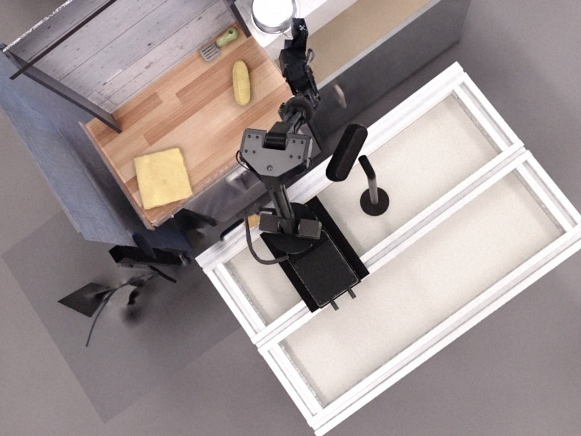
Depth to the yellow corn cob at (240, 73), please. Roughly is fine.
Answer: 1.4m
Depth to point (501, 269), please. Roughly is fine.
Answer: 1.3m
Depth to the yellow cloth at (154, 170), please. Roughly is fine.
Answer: 1.4m
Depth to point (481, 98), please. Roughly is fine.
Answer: 1.3m
